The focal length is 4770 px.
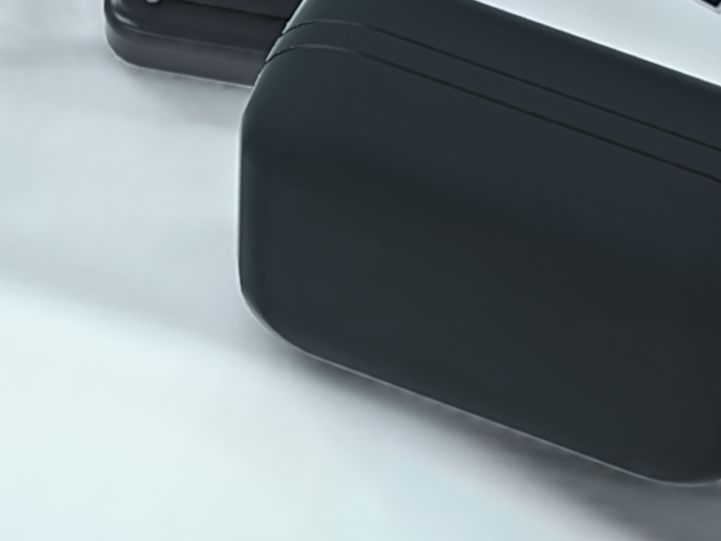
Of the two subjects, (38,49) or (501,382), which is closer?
(501,382)

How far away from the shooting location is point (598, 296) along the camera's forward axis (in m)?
2.221

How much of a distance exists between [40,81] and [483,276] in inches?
13.48

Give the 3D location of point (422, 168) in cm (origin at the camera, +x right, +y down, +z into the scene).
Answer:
(2.9, -4.7, 221.1)

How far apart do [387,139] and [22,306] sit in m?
0.279

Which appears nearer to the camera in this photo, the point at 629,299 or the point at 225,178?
the point at 629,299

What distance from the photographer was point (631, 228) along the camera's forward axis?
7.189ft

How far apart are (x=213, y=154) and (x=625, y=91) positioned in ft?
1.013

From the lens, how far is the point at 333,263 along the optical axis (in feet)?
7.509

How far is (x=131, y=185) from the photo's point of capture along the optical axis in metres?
2.449

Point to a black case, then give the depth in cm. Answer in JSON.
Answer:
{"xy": [628, 258], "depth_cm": 219.6}

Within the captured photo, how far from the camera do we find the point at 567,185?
2198 mm

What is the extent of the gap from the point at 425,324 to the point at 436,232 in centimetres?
8.0

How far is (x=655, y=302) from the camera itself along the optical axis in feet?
7.244

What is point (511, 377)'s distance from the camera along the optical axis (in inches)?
90.80

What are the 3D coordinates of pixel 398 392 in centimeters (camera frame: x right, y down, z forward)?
(1.9, 6.1, 238.5)

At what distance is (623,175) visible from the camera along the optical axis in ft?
7.218

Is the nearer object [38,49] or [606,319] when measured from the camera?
[606,319]
